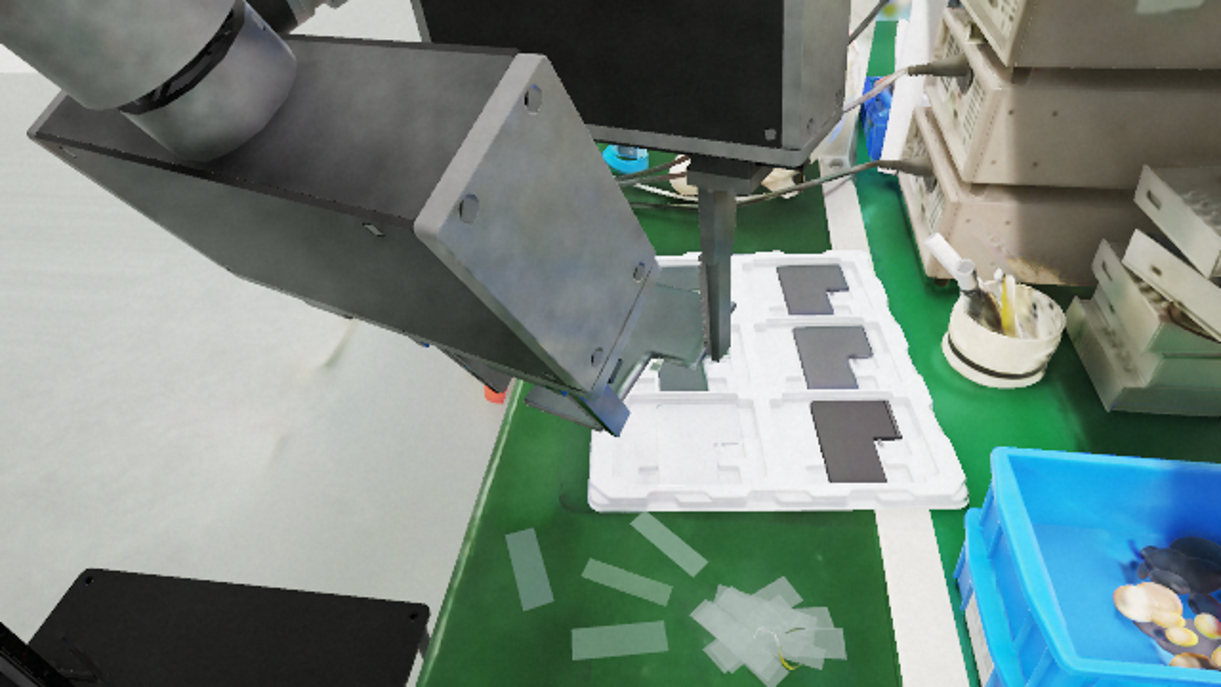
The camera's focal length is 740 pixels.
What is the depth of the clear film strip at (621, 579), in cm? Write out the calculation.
Physical size ≈ 6.1 cm
Opposite edges: (585, 567), (669, 596)
Size in the image = √((669 − 585)² + (596 − 567)²) = 89 px
Distance = focal length × physical size / size in the image = 740 × 6.1 / 89 = 50.7 cm
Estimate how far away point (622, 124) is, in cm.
26.7
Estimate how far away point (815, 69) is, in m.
0.229
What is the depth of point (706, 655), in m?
0.470
